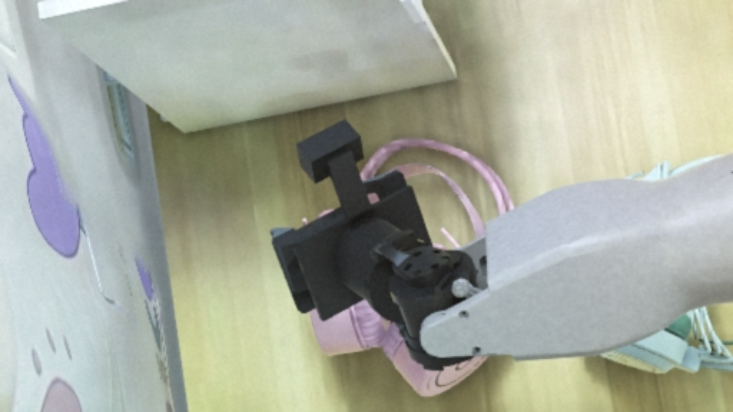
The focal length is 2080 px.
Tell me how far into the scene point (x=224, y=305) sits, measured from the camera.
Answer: 5.8 ft
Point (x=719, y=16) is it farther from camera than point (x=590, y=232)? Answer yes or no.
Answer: yes
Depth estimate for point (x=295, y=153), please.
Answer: 5.9 ft
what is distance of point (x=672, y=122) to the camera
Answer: 5.7 ft
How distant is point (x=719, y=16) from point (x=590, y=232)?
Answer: 1.4 ft
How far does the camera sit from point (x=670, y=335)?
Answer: 5.3 ft
